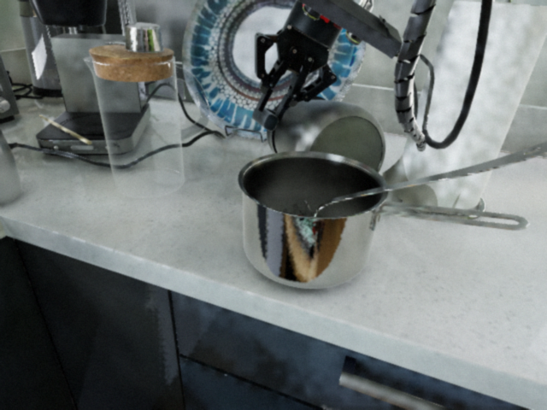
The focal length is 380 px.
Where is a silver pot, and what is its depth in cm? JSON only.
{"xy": [338, 227], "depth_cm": 38.1}
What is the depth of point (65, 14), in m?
0.630
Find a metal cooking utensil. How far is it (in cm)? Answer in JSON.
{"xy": [440, 177], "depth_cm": 39.3}
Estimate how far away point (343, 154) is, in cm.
56.2
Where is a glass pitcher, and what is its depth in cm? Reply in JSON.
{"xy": [132, 113], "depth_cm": 52.5}
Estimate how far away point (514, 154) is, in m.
0.369
